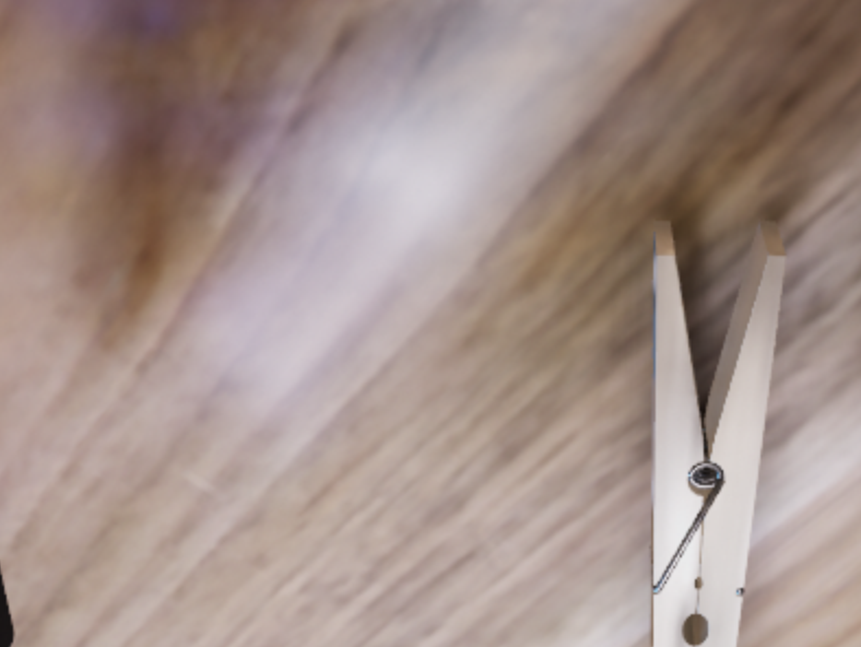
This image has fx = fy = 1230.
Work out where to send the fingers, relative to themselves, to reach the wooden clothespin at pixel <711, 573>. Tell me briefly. Shift 3.4 cm to the right, 2.6 cm down and 2.8 cm forward.
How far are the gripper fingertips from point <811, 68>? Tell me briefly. The gap is 6.5 cm.
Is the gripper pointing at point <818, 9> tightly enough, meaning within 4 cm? No.
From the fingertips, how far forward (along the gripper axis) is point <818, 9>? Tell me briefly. Approx. 3.3 cm.
